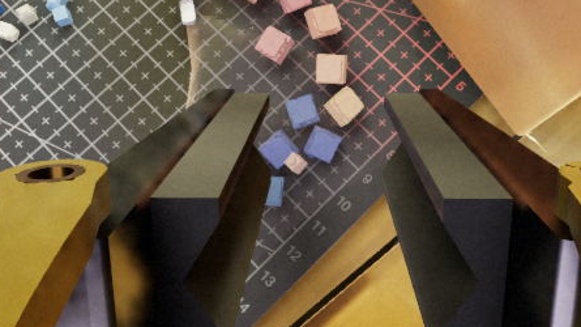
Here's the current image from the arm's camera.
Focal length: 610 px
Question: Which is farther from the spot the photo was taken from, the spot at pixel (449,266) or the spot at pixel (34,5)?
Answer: the spot at pixel (34,5)

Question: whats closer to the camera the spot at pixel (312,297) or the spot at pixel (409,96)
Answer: the spot at pixel (409,96)

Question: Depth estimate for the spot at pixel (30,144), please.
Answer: ~183 mm

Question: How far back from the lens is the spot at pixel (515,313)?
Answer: ~65 mm

